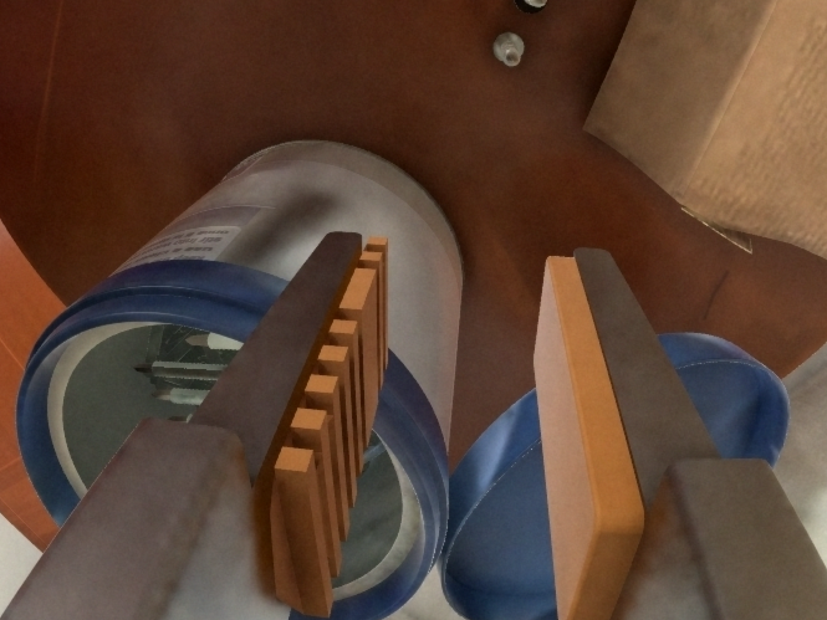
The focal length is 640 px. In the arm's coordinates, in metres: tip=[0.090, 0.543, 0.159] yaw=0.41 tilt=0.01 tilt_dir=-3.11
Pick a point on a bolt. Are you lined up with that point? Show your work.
Bolt: pixel (164, 370)
Spot straight below the gripper: (483, 70)
Error right in the image ≈ -0.115 m
Error up in the image ≈ -0.105 m
Image right, in the arm's axes = (cos(yaw), sin(yaw)) = (cos(0.41), sin(0.41)) = (0.917, 0.399)
Image up, in the arm's axes = (-sin(yaw), cos(yaw)) = (-0.399, 0.917)
Move = error right * image right + error up * image up = -0.115 * (0.917, 0.399) + (-0.105) * (-0.399, 0.917) = (-0.064, -0.142) m
Target = tip + move = (0.090, 0.543) + (-0.064, -0.142) = (0.026, 0.401) m
Distance to move = sqrt((-0.064)^2 + (-0.142)^2) = 0.156 m
Lined up (within 0.02 m)? 0.156 >= 0.02, so no
